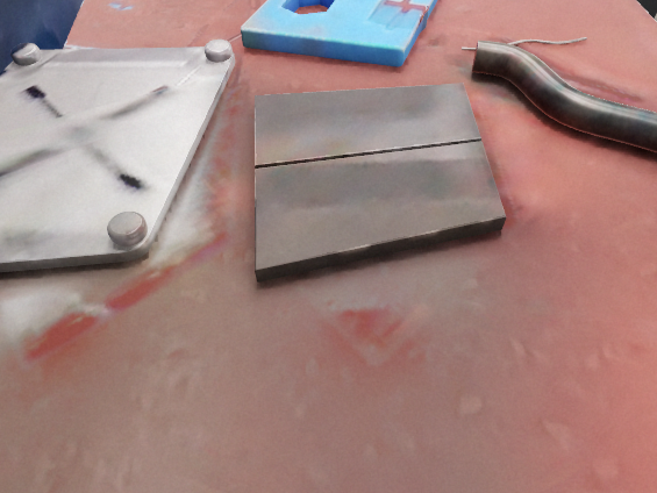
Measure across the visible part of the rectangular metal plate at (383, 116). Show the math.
Physical size: about 14.9 cm
Edge pixels: (254, 132), (470, 106)
Size in pixels = sqrt((470 - 254)^2 + (132 - 106)^2) = 218 px
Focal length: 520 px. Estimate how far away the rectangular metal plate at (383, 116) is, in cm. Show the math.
Distance from the camera = focal length * physical size / size in pixels = 520 * 14.9 / 218 = 35.5 cm
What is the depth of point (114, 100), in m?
0.38
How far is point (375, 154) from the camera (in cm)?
33.2
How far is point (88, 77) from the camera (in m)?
0.40
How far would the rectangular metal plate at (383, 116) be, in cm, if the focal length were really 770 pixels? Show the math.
Distance from the camera = focal length * physical size / size in pixels = 770 * 14.9 / 218 = 52.6 cm
